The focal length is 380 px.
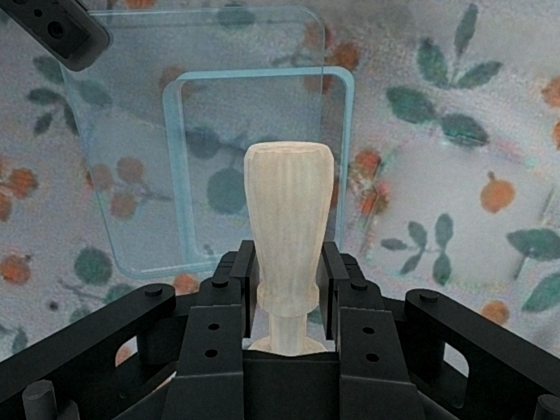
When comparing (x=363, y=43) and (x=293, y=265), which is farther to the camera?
(x=363, y=43)

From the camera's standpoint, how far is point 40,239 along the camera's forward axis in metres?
0.294

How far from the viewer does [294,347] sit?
0.473 feet

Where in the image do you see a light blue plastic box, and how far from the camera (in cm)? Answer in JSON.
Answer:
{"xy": [338, 231], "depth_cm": 29.1}

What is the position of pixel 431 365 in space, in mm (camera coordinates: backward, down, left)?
(-105, 42, -41)

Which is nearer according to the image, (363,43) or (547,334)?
(363,43)

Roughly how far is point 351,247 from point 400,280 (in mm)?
49

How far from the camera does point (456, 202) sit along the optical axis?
0.285m

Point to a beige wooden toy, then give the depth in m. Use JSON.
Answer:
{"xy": [295, 220], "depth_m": 0.122}

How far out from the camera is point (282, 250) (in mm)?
127

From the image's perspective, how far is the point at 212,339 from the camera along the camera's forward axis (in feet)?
0.257

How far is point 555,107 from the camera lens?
266mm

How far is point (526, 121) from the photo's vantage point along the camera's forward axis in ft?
0.881

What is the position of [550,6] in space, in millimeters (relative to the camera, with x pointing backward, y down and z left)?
(-247, -134, -178)

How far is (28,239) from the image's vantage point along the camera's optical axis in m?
0.294

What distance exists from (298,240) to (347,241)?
176 millimetres

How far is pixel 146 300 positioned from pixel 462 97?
252mm

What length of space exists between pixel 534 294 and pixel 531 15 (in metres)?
0.208
